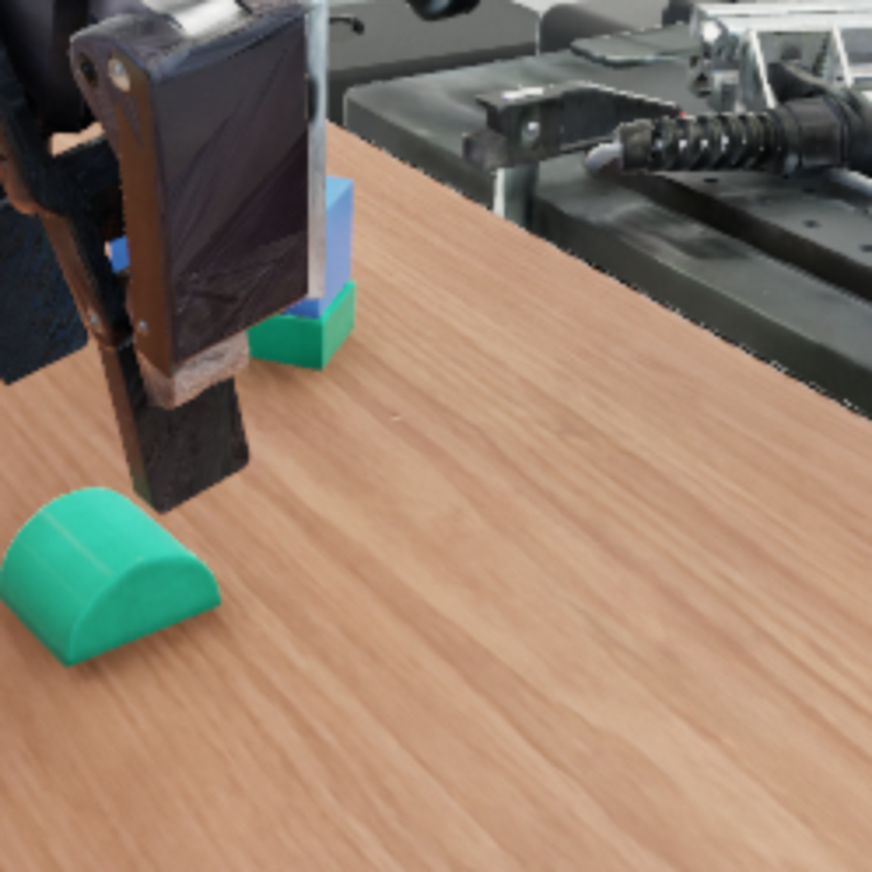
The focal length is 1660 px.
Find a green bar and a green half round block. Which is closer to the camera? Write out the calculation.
Green bar: at (299, 348), depth ≈ 43.3 cm
Green half round block: at (117, 593), depth ≈ 32.0 cm
Depths: 32.0 < 43.3
Answer: green half round block
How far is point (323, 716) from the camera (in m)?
0.307
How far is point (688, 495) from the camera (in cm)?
37.9
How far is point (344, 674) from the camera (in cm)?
31.9
